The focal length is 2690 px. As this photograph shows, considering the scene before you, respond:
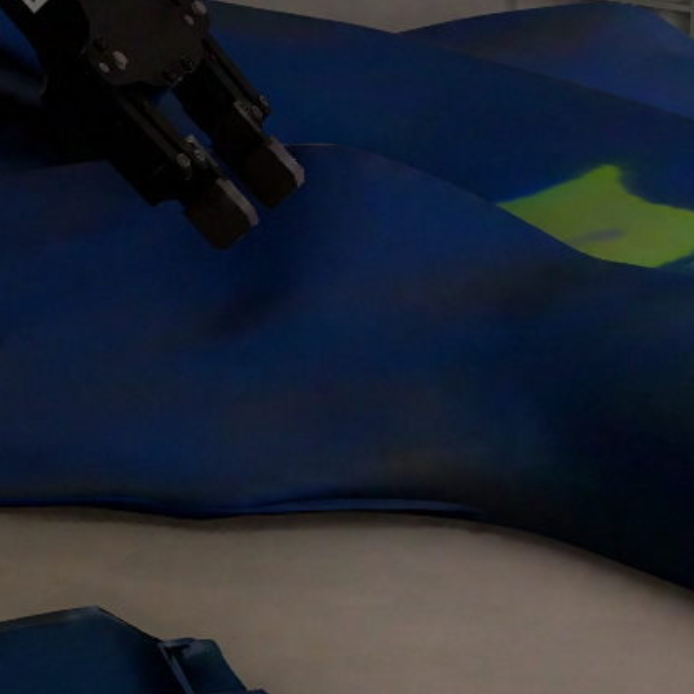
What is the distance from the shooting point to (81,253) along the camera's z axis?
1025 millimetres

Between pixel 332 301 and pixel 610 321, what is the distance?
10.7 cm

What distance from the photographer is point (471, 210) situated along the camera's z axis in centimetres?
100.9

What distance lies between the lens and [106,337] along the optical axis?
3.214 ft

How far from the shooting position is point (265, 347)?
96.0 cm

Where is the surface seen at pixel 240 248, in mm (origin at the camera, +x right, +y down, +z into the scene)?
(-40, -37, 1011)

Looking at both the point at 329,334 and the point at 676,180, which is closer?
the point at 329,334

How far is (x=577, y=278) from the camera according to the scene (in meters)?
0.964

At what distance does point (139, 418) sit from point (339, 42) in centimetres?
25.7

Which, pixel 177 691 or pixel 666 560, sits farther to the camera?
pixel 666 560

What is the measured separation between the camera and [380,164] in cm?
102.6

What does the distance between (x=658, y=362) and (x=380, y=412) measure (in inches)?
3.82

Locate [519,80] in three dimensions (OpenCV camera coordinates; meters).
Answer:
(0.073, -0.113, 1.137)

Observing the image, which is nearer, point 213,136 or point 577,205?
point 213,136

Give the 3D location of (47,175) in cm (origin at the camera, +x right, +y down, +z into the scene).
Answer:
(-12.0, -6.9, 107.5)

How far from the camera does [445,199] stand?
1.014m

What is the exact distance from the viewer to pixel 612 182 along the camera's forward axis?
1.049 meters

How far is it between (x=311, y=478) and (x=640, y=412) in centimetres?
11.3

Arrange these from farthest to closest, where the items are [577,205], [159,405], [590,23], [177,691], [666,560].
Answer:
[590,23], [577,205], [159,405], [666,560], [177,691]

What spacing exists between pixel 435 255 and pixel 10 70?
0.215 m

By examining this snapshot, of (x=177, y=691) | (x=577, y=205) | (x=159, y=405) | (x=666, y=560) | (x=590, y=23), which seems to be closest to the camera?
(x=177, y=691)

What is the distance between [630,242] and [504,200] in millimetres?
53

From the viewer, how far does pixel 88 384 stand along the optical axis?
955 millimetres
